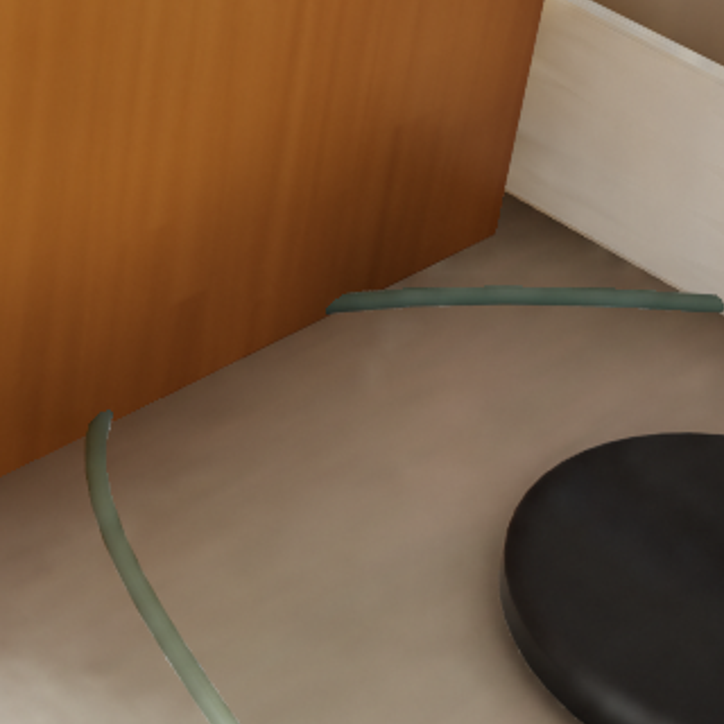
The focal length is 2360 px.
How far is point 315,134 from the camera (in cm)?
122.0

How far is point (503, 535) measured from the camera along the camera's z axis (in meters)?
1.182

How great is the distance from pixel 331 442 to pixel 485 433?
0.085m

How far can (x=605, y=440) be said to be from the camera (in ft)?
4.140

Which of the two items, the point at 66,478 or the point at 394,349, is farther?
the point at 394,349

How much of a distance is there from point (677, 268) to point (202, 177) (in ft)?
1.146

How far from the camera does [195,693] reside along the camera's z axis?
3.426 ft

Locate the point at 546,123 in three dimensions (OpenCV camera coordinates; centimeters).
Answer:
(11.1, -14.3, 141.8)

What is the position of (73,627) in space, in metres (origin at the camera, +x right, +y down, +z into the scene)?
(-0.131, 0.120, 1.079)

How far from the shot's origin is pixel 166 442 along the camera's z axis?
1.202 metres

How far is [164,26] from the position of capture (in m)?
1.083

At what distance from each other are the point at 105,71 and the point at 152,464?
219 millimetres

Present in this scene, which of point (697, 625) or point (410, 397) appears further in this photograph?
point (410, 397)

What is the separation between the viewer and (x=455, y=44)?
50.41 inches

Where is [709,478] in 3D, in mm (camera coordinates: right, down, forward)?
(175, 59, 1204)

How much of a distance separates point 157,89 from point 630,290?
0.375 meters

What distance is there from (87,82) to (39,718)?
0.282 meters

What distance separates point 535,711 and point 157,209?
30.0 cm

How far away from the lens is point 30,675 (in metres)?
1.049

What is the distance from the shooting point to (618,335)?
4.420 feet
